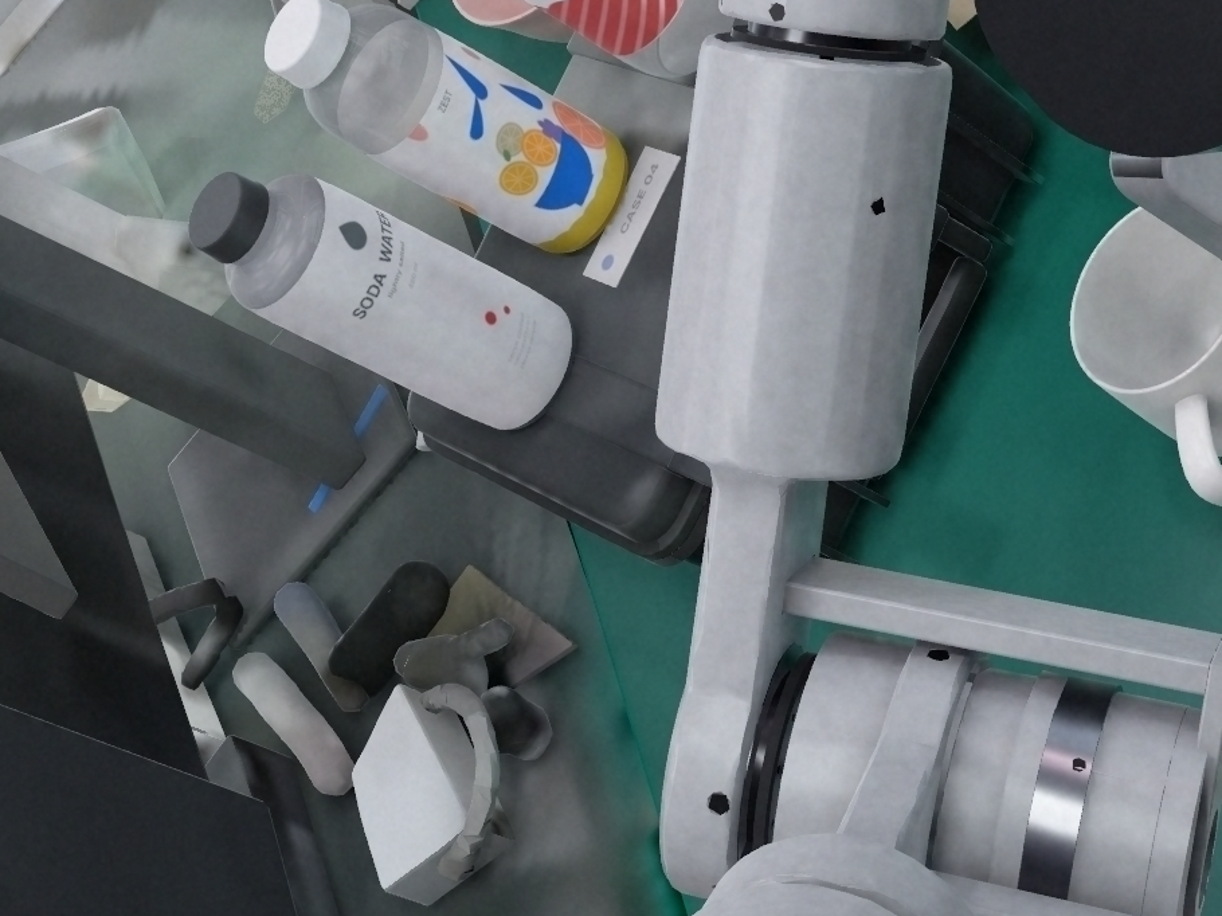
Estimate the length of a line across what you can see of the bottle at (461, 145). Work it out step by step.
Actual size ≈ 6.5 cm
Edge pixels: (436, 193), (504, 67)
Apparent size = √((504 - 436)² + (193 - 67)²) = 143 px
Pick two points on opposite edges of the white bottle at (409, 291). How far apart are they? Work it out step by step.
Actual size ≈ 6.5 cm
Edge pixels: (371, 370), (436, 239)
Apparent size = √((436 - 371)² + (370 - 239)²) = 146 px
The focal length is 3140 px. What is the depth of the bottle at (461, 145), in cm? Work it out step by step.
Distance from the camera = focal length · actual size / apparent size = 3140 · 6.5 / 143 = 142.7 cm
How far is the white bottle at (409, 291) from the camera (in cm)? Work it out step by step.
Distance from the camera = focal length · actual size / apparent size = 3140 · 6.5 / 146 = 139.8 cm
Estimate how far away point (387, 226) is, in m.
1.380
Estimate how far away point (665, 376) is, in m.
0.913
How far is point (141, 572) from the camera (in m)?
1.855
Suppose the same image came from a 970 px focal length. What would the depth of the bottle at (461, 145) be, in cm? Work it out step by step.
Distance from the camera = focal length · actual size / apparent size = 970 · 6.5 / 143 = 44.1 cm
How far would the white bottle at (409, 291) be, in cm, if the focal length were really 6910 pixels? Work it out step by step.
Distance from the camera = focal length · actual size / apparent size = 6910 · 6.5 / 146 = 307.6 cm
